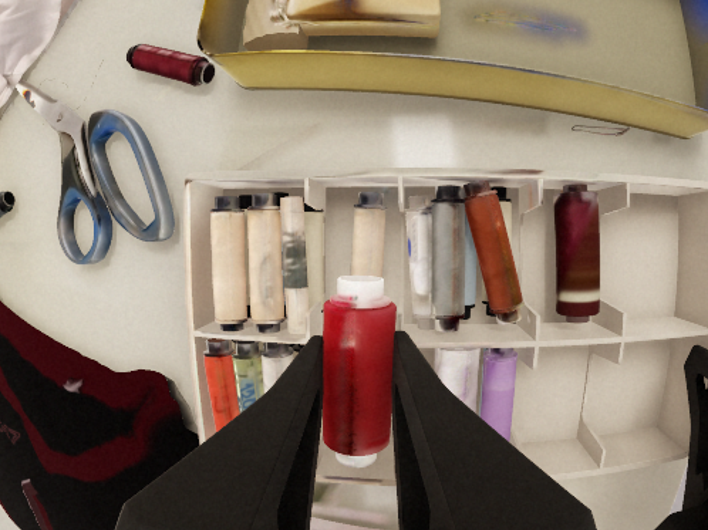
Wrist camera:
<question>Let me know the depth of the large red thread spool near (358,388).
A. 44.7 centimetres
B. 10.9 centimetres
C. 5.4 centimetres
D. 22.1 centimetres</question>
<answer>B</answer>
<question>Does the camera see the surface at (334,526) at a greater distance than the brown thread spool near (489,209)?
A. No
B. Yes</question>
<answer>B</answer>
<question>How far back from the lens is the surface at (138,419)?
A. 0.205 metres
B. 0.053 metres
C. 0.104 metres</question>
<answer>A</answer>
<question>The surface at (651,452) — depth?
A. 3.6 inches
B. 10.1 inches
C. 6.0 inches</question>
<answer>C</answer>
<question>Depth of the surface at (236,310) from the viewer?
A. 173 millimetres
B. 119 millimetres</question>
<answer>A</answer>
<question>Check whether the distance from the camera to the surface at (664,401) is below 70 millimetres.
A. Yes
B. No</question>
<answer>B</answer>
